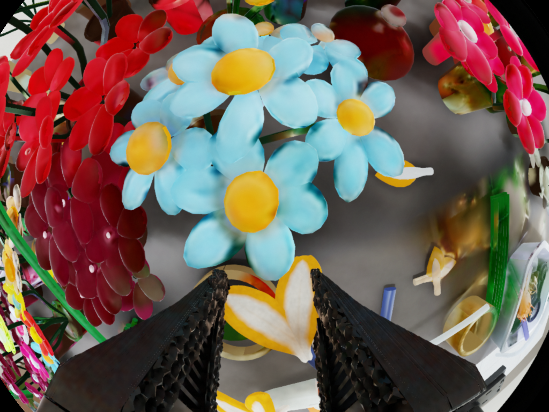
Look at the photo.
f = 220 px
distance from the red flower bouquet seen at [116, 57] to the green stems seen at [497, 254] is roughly three hundred thirty millimetres
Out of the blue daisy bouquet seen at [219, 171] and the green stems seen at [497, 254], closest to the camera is the blue daisy bouquet.
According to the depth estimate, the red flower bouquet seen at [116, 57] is fifty-seven millimetres from the camera.
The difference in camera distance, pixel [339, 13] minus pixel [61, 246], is forty-two millimetres.
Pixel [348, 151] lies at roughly seventy-one millimetres from the camera.
